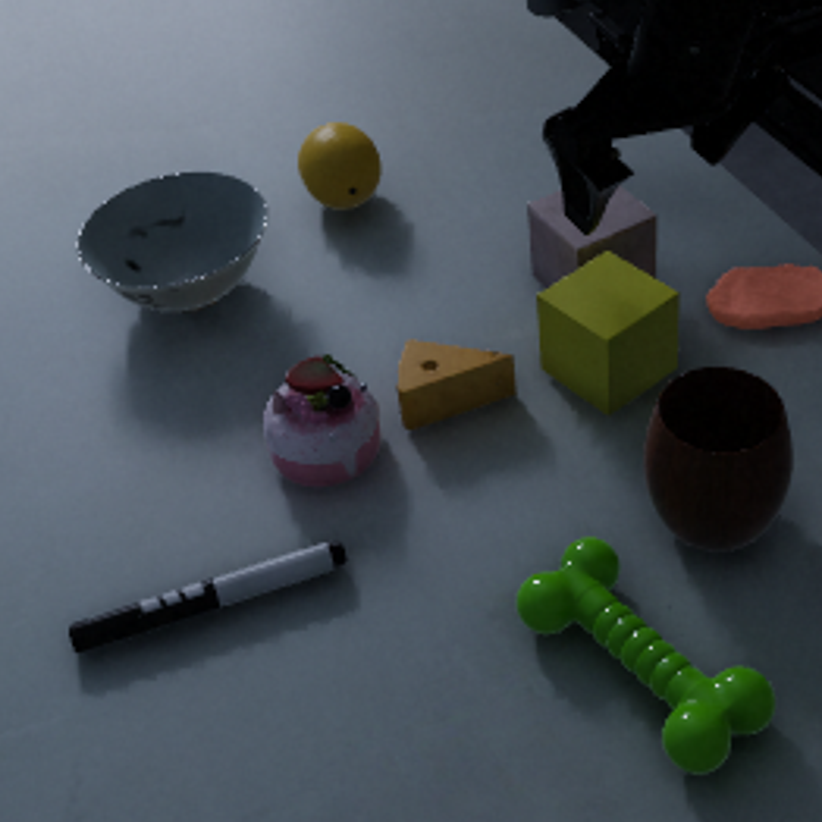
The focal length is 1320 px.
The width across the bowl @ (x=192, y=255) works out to five inches.
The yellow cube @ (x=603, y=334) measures four inches across.
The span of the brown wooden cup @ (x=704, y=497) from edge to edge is three inches.
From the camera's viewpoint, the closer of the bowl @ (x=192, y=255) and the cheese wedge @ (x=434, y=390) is the cheese wedge.
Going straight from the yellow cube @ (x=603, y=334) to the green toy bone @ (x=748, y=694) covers nine inches.
